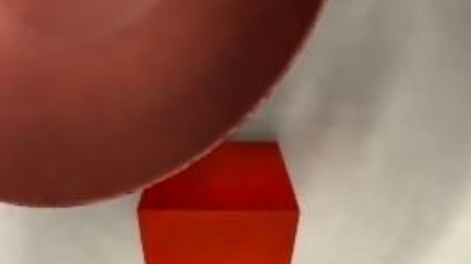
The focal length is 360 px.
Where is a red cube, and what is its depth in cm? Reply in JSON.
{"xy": [241, 208], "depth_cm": 11.5}
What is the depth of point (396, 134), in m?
0.161
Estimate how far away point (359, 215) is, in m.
0.183
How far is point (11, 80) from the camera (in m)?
0.128
